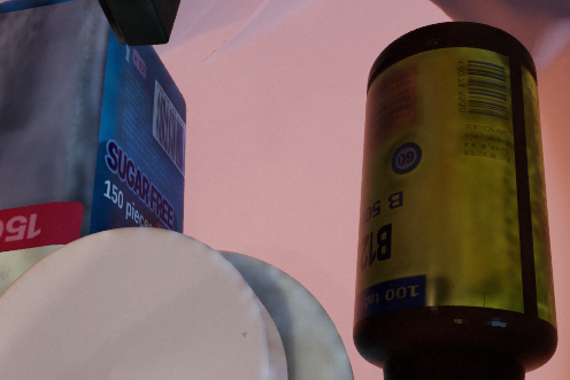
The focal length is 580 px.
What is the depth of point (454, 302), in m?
0.12
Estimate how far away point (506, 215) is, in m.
0.13
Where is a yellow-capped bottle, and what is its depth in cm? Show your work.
Pixel: (447, 190)
Edges: (359, 203), (548, 210)
Size in the image = sqrt((548 - 359)^2 + (210 - 203)^2) = 189 px
Real size: about 4.5 cm
Depth = focal length * real size / size in the image = 580 * 4.5 / 189 = 13.8 cm
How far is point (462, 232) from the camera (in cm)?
12.6
